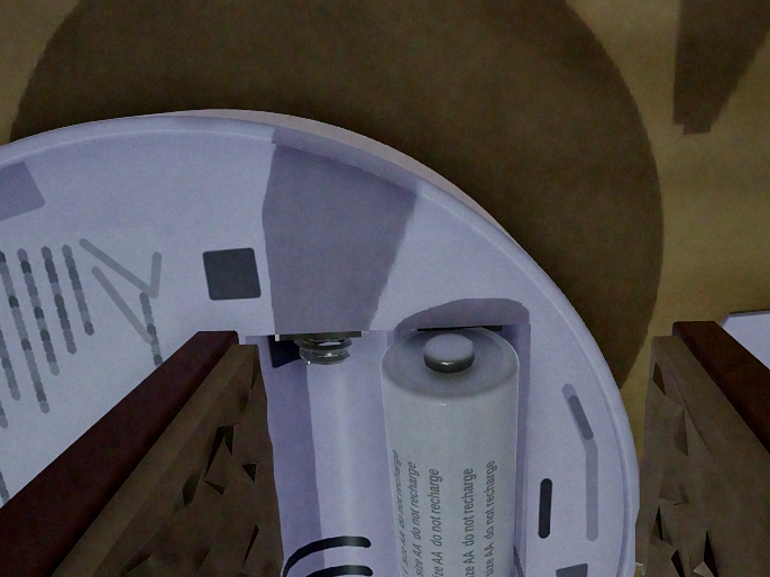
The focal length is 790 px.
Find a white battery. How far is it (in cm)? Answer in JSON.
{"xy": [452, 552], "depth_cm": 8.6}
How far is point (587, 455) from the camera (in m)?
0.09
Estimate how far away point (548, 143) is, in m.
0.11
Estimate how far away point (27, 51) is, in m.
0.11
